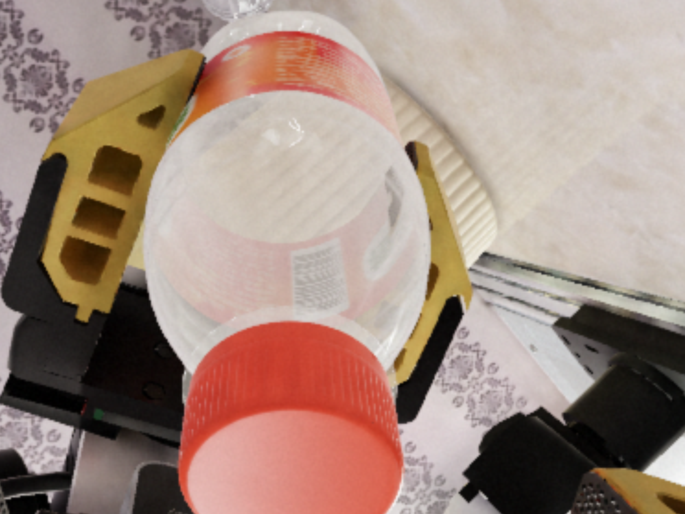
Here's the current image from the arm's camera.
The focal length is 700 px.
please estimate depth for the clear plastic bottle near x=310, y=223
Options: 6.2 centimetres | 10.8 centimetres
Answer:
10.8 centimetres
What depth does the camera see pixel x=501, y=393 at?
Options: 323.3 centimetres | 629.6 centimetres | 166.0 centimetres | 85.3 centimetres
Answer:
85.3 centimetres
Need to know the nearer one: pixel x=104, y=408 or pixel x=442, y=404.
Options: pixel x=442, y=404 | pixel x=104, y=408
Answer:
pixel x=104, y=408
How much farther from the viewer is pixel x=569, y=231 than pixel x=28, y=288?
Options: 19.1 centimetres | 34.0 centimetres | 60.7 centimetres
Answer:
34.0 centimetres
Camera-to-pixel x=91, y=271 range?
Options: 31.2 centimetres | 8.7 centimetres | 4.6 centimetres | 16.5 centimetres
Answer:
16.5 centimetres
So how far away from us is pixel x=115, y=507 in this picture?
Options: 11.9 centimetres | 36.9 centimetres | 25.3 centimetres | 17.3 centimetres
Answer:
17.3 centimetres
